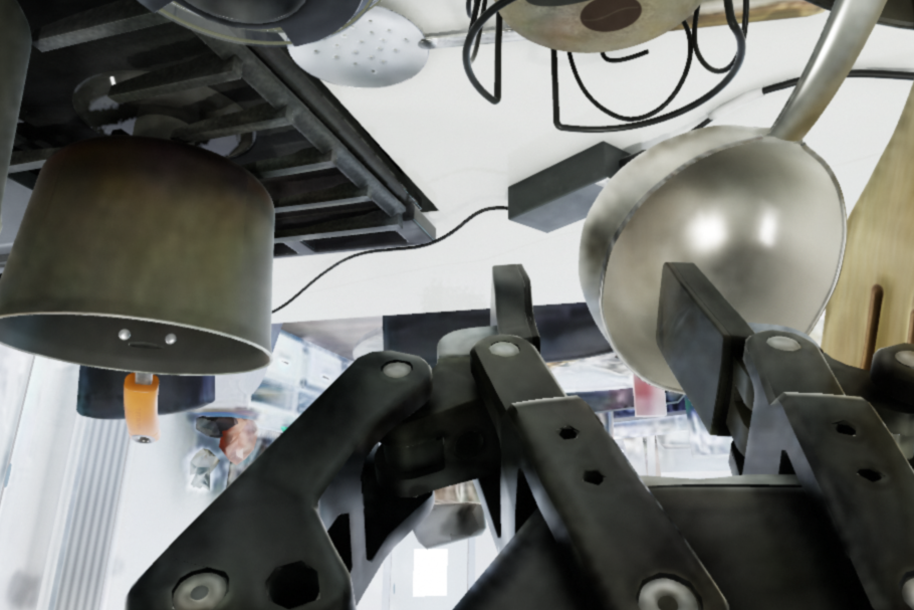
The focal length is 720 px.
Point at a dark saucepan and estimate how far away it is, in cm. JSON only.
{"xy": [154, 290], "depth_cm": 43.9}
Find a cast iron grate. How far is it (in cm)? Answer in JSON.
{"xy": [327, 153], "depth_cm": 52.4}
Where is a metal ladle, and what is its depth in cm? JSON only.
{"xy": [690, 210], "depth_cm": 21.4}
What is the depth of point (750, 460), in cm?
11.8
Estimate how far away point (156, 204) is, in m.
0.461
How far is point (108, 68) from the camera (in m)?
0.510
